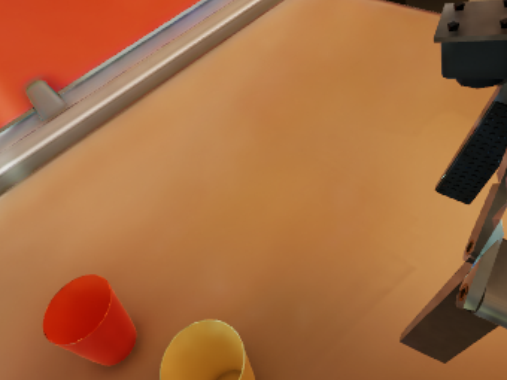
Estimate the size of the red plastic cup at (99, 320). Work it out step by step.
Physical span ≈ 10.0 cm
Edge pixels: (52, 299), (136, 336)
Span in pixels = √((136 − 52)² + (336 − 299)²) = 92 px
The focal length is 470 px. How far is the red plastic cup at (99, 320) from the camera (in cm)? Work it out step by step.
Depth = focal length × physical span / span in pixels = 470 × 10.0 / 92 = 51.1 cm
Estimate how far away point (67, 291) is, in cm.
51.1
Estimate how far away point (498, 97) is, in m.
0.232
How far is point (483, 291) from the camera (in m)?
0.143
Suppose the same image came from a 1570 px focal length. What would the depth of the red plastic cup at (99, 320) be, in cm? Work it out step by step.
Depth = focal length × physical span / span in pixels = 1570 × 10.0 / 92 = 170.7 cm
